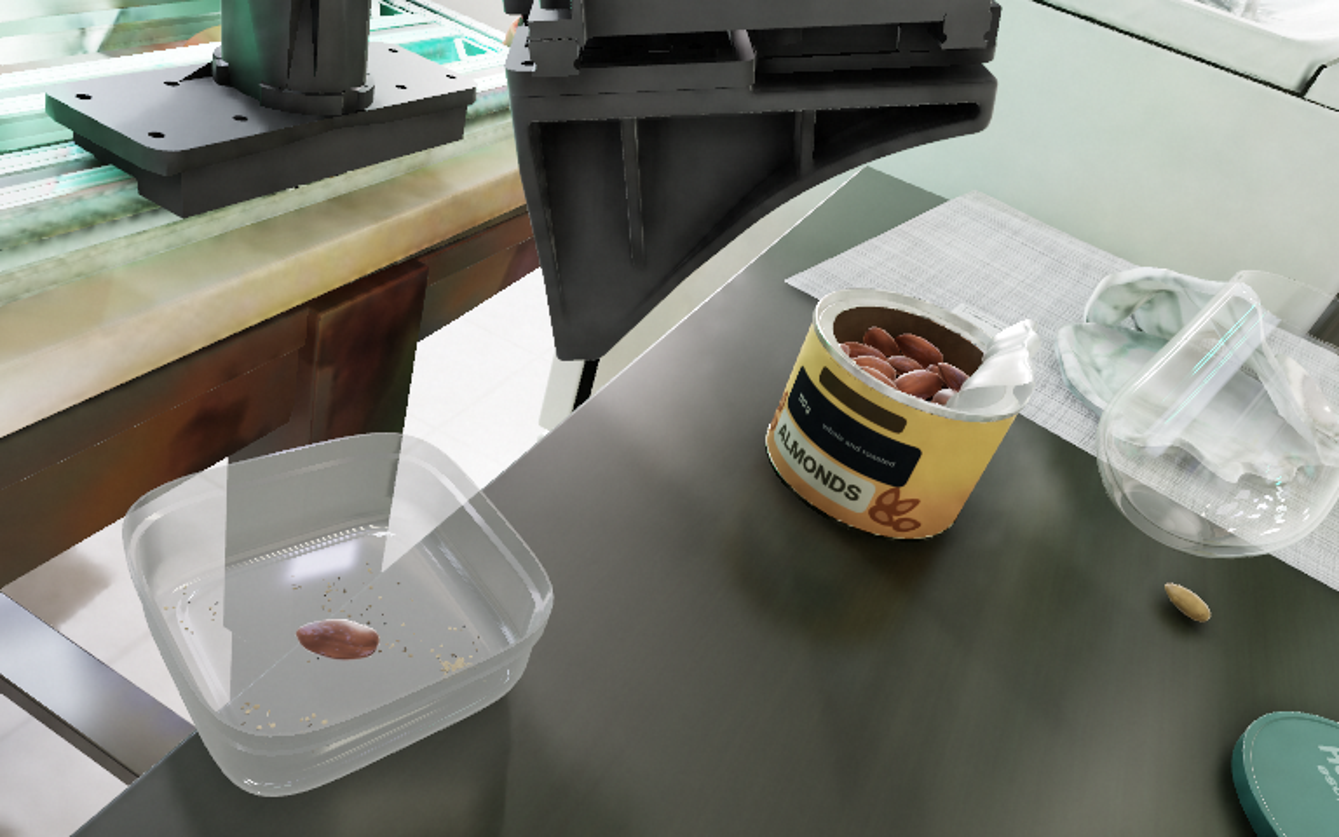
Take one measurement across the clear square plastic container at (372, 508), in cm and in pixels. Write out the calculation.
Physical span ~ 9.3 cm
Opposite edges: (168, 671), (500, 512)
Span in pixels = sqrt((500 - 168)**2 + (671 - 512)**2) = 368 px
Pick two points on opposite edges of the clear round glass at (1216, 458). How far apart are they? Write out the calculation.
Physical span ~ 10.6 cm
Opposite edges: (1216, 292), (1216, 557)
Span in pixels = 557 - 292 = 265 px
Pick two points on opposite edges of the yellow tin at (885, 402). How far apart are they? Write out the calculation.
Physical span ~ 8.0 cm
Opposite edges: (793, 367), (997, 446)
Span in pixels = sqrt((997 - 793)**2 + (446 - 367)**2) = 219 px
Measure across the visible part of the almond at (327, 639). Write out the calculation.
Physical span ~ 2.0 cm
Opposite edges: (298, 639), (379, 639)
Span in pixels = 379 - 298 = 81 px
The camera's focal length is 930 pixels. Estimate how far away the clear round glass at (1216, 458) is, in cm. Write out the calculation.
Distance from the camera = focal length * physical span / span in pixels = 930 * 10.6 / 265 = 37.2 cm
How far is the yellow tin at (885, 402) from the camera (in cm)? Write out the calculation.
Distance from the camera = focal length * physical span / span in pixels = 930 * 8.0 / 219 = 34.0 cm
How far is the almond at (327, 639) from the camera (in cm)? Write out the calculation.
Distance from the camera = focal length * physical span / span in pixels = 930 * 2.0 / 81 = 23.0 cm
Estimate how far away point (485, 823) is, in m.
0.224
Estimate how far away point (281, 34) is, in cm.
39.3
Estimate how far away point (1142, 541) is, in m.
0.402
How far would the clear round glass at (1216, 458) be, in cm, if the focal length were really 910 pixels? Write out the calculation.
Distance from the camera = focal length * physical span / span in pixels = 910 * 10.6 / 265 = 36.4 cm
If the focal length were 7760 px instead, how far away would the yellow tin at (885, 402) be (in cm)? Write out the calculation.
Distance from the camera = focal length * physical span / span in pixels = 7760 * 8.0 / 219 = 283.5 cm
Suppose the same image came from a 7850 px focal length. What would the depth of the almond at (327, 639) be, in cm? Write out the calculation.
Distance from the camera = focal length * physical span / span in pixels = 7850 * 2.0 / 81 = 193.8 cm
